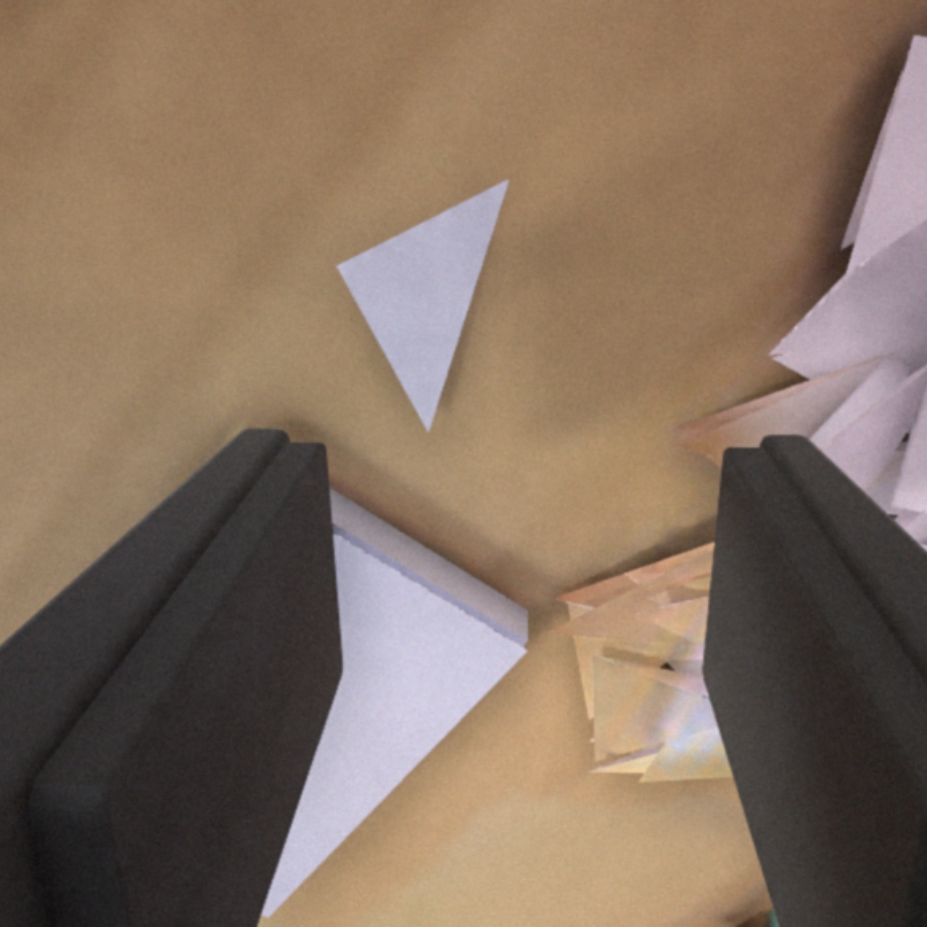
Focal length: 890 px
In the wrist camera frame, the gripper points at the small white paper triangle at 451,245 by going up.
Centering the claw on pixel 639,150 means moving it 0.012 meters right and 0.033 meters up.
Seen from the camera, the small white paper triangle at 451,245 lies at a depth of 0.093 meters.
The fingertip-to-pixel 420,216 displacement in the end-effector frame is 0.011 meters left, 0.026 meters up and 0.027 meters forward.
